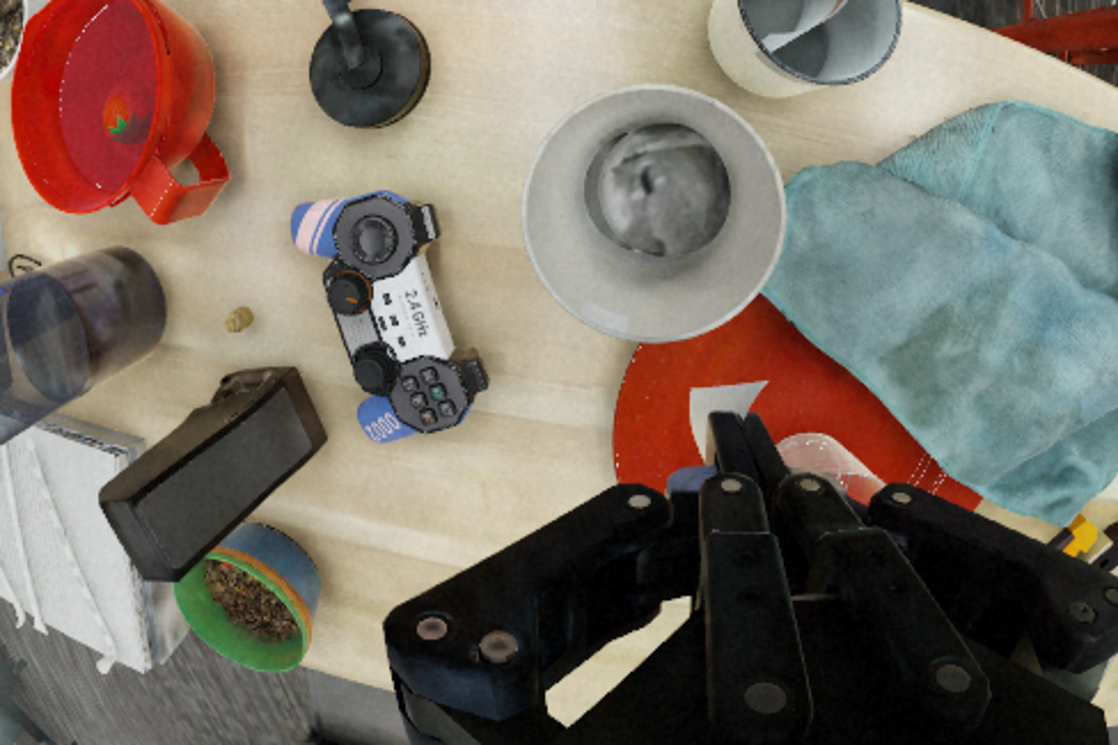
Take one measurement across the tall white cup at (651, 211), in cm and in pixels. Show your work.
Real size ≈ 9.9 cm
Endpoints: (559, 119), (746, 307)
Size in pixels = √((746 - 559)² + (307 - 119)²) = 265 px
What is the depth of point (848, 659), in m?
0.076
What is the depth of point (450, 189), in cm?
34.9
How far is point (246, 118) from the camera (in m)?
0.344
